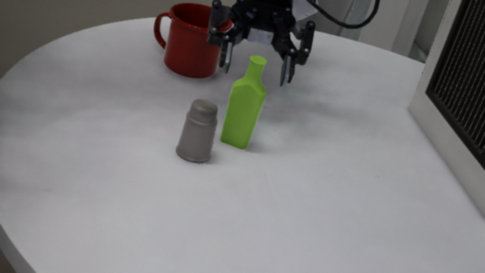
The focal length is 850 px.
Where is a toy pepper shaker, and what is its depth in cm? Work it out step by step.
Pixel: (192, 133)
Opposite edges: (191, 162), (203, 98)
Size in the image = sqrt((203 - 191)**2 + (162 - 98)**2) = 65 px
True size ~ 7.8 cm
Depth = focal length * true size / size in the image = 850 * 7.8 / 65 = 102.0 cm
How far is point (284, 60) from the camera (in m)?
1.067
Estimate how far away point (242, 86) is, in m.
1.028
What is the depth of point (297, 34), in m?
1.104
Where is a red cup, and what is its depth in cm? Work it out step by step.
Pixel: (181, 47)
Opposite edges: (179, 3), (195, 78)
Size in the image = sqrt((195 - 179)**2 + (78 - 3)**2) = 77 px
True size ~ 11.2 cm
Depth = focal length * true size / size in the image = 850 * 11.2 / 77 = 123.6 cm
